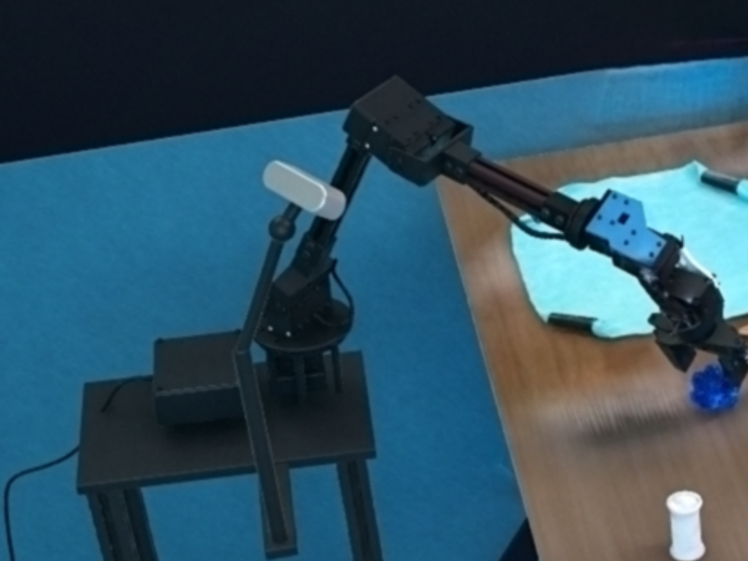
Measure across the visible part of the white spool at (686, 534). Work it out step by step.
Actual span ≈ 5.8 cm
Endpoints: (683, 491), (688, 560)
Span in pixels = √((688 − 683)² + (560 − 491)²) = 69 px
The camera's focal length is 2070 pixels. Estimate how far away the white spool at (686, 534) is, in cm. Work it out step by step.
Distance from the camera = focal length × actual span ÷ span in pixels = 2070 × 5.8 ÷ 69 = 174.0 cm
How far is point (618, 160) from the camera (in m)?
2.345
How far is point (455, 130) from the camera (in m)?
1.879
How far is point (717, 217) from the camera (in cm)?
221.1
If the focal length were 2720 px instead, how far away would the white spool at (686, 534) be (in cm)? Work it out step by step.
Distance from the camera = focal length × actual span ÷ span in pixels = 2720 × 5.8 ÷ 69 = 228.6 cm
